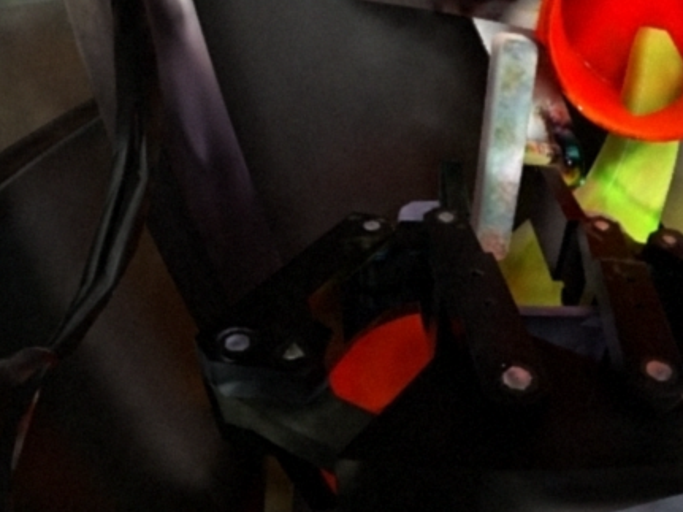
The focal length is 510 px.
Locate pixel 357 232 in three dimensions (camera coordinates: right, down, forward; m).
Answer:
(0.004, -0.005, 0.118)

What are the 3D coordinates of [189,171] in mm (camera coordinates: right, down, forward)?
(-43, -22, 137)

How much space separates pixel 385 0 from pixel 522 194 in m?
0.099

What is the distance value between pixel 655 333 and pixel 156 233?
120mm

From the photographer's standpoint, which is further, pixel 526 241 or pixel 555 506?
pixel 526 241

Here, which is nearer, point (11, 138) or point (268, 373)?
point (268, 373)

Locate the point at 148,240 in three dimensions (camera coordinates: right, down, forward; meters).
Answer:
(-0.082, -0.005, 0.208)

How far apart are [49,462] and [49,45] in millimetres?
138

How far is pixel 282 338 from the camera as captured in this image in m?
0.090

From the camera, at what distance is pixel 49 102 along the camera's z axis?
15.5 centimetres

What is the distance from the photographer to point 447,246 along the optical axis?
0.113m

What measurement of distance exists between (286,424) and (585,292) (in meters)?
0.072

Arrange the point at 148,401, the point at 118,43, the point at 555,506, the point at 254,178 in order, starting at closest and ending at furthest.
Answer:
the point at 555,506 < the point at 118,43 < the point at 148,401 < the point at 254,178

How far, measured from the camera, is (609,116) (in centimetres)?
15.6

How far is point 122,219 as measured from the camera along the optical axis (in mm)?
95

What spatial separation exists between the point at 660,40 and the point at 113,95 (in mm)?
179

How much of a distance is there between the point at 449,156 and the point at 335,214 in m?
0.052

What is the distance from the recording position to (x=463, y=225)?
0.395ft

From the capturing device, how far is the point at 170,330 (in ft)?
0.689

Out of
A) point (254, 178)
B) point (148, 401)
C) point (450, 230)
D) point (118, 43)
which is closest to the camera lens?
point (118, 43)

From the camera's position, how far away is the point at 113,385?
15.6cm

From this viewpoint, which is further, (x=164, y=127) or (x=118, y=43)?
(x=164, y=127)

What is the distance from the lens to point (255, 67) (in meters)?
0.180
